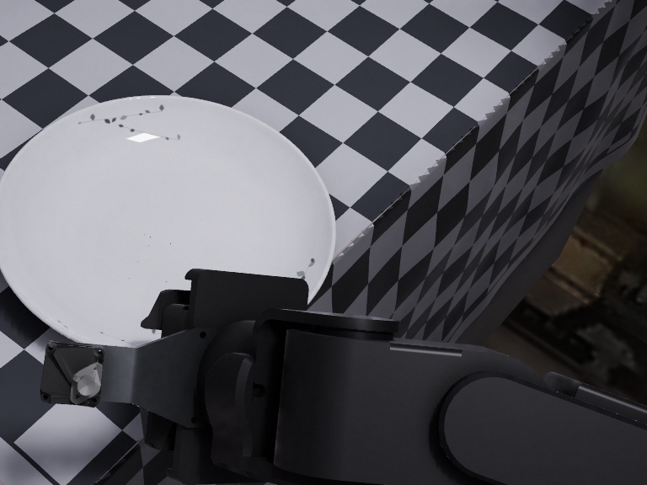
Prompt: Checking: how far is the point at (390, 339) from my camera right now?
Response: approximately 18.8 in

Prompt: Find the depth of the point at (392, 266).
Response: approximately 32.8 in

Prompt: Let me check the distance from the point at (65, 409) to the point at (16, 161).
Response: approximately 6.5 in

